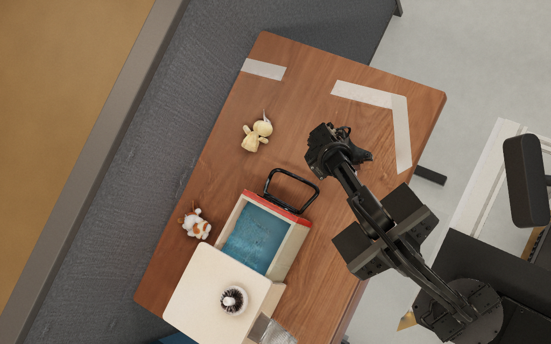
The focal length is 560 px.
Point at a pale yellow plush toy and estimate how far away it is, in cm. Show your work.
Pixel: (248, 144)
Edges: (241, 146), (270, 122)
Apparent size = √((270 − 241)² + (146 − 122)²) = 38 px
True size ≈ 7.2 cm
Distance = focal length × true size ÷ apparent size = 560 × 7.2 ÷ 38 = 106.1 cm
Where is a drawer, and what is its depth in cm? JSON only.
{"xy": [274, 205], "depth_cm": 96.1}
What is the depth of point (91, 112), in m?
1.332
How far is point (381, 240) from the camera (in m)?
0.581
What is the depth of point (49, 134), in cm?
136.2
